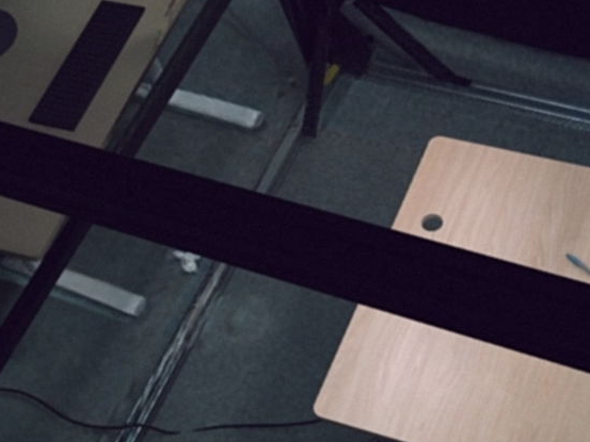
[request] How much more distant from the viewpoint is the spot at pixel column 576, row 420 than the spot at pixel column 185, row 177?
[A] 0.98 m
[B] 4.72 m
[C] 2.79 m
[D] 1.65 m
[reply] [D]
[request] Report the depth value at the spot at pixel column 384, row 142.
[A] 1.07 m
[B] 4.11 m
[C] 2.10 m
[D] 8.05 m
[reply] [B]
[request] How much is the distance from the spot at pixel column 90, row 42 to the spot at pixel column 384, row 142?
[A] 0.48 m
[B] 1.05 m
[C] 5.05 m
[D] 2.30 m
[reply] [B]
